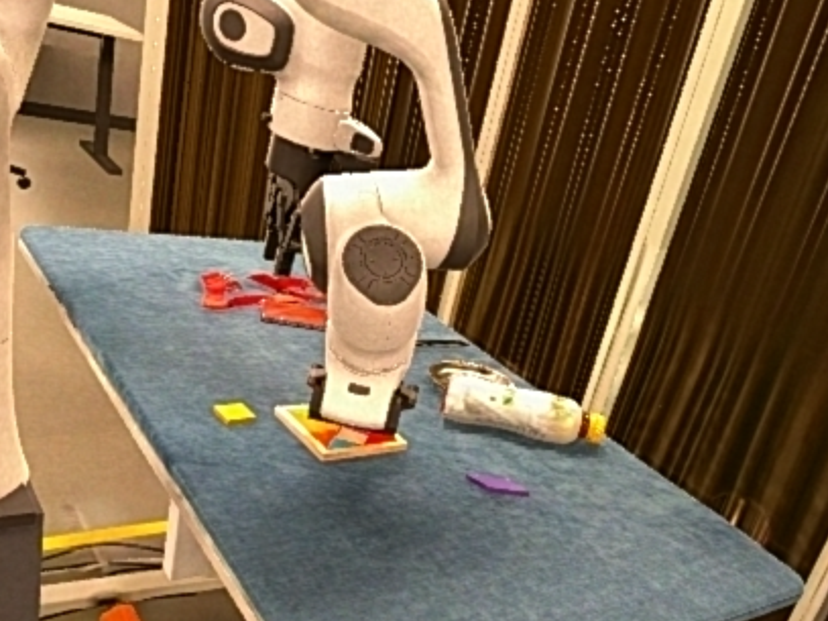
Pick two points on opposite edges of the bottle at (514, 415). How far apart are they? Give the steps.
Physical span ≈ 5.8 cm
Opposite edges: (511, 431), (520, 388)
Span in the image = √((520 - 511)² + (431 - 388)²) = 44 px
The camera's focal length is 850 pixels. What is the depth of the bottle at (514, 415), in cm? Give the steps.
Distance from the camera = focal length × physical span / span in the image = 850 × 5.8 / 44 = 112.0 cm
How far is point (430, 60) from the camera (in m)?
0.730
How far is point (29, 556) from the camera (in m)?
0.754
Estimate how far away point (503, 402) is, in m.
1.113
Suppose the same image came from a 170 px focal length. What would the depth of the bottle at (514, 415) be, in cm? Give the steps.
Distance from the camera = focal length × physical span / span in the image = 170 × 5.8 / 44 = 22.4 cm
